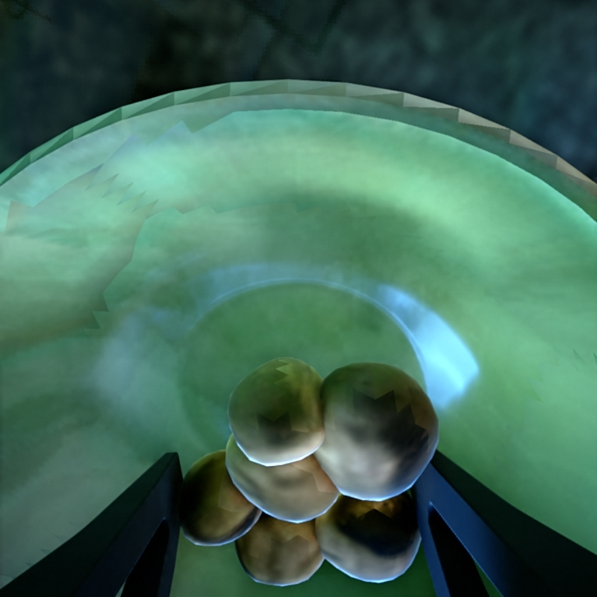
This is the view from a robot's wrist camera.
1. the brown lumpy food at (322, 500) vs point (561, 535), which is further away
the brown lumpy food at (322, 500)
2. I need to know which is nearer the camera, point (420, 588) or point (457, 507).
point (457, 507)
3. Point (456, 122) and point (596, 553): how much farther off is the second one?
44 millimeters
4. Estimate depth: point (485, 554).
69 millimeters
